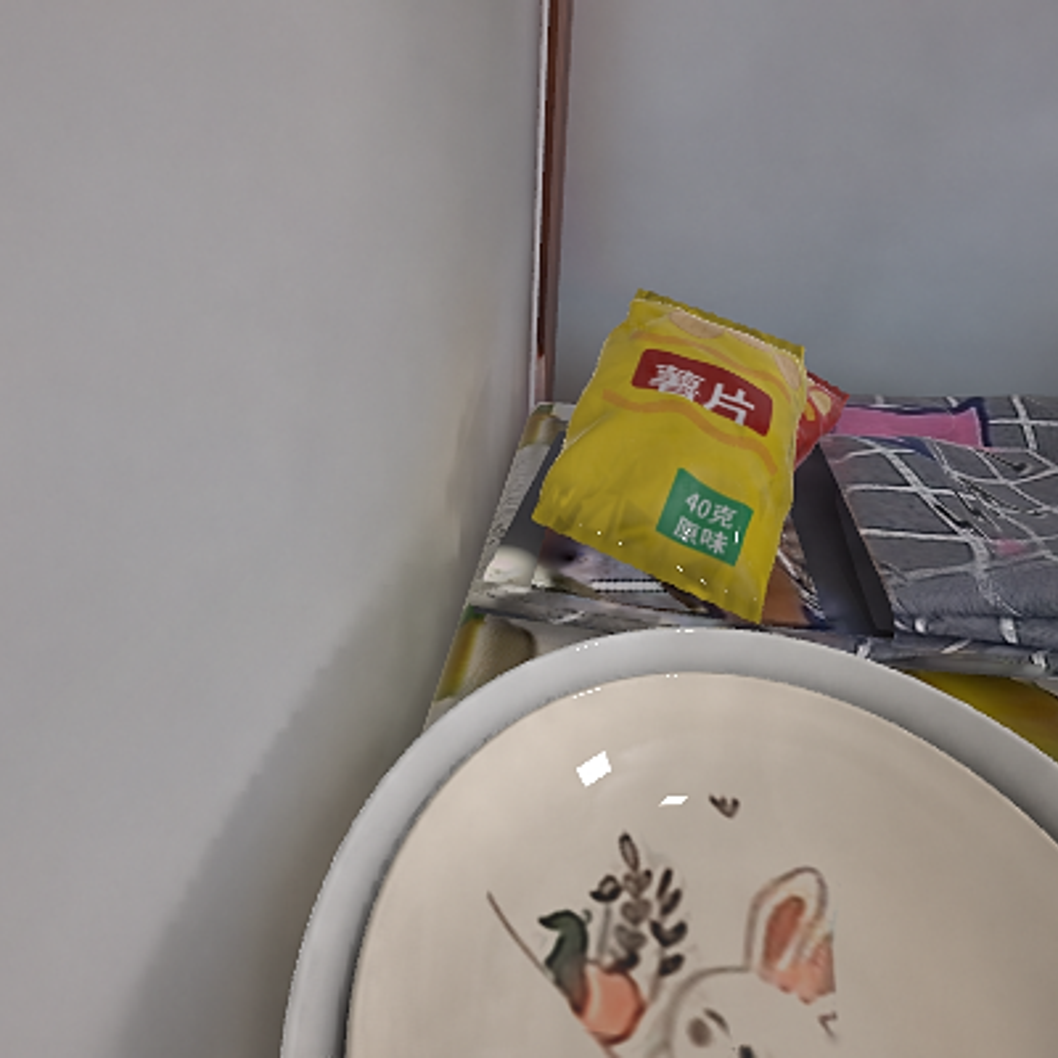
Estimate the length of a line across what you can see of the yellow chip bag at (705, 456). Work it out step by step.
Actual span ~ 11.2 cm
Edges: (574, 409), (793, 489)
Apparent span = sqrt((793 - 574)**2 + (489 - 409)**2) = 233 px
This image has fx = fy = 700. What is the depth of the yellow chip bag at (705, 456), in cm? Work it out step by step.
Depth = focal length * actual span / apparent span = 700 * 11.2 / 233 = 33.6 cm
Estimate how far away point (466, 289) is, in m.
0.356
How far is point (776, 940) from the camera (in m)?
0.203
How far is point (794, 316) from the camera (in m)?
0.663
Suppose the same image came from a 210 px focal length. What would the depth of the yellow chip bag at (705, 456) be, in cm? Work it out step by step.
Depth = focal length * actual span / apparent span = 210 * 11.2 / 233 = 10.1 cm
